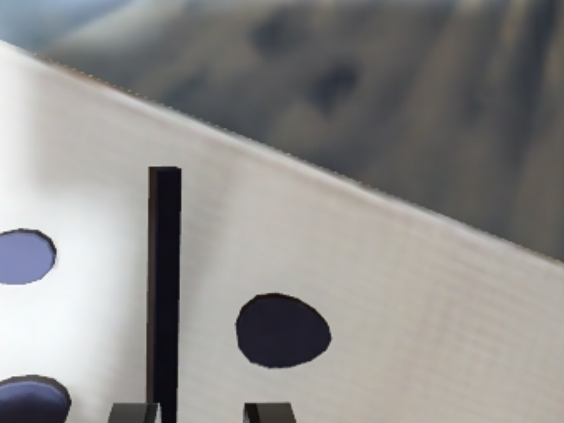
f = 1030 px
Q1. In this picture, how far from the camera is the surface at column 32, row 263?
(A) 16.3cm
(B) 35.5cm
A1. A

Q2. Checking: how far is the long dark blue strip at column 167, row 242 from my camera right now?
(A) 26.9cm
(B) 10.0cm
(C) 16.4cm
A2. C

Q3. Estimate depth: the dark blue petal at column 22, row 407.
(A) 7.6cm
(B) 3.5cm
(C) 16.7cm
(D) 36.8cm
A3. C

Q4. How far away does the surface at column 220, row 189 sit from the point where this was shot?
(A) 4.8cm
(B) 16.9cm
(C) 9.0cm
(D) 31.5cm
A4. B

Q5. the surface at column 526, row 345 further than 9.3cm from cam
(A) Yes
(B) No
A5. A

Q6. Work out how far the surface at column 320, row 295 is from the camera's viewpoint.
(A) 17.3cm
(B) 7.8cm
(C) 11.6cm
A6. A

Q7. camera to the surface at column 97, row 317 distance pls
(A) 17.1cm
(B) 10.9cm
A7. A

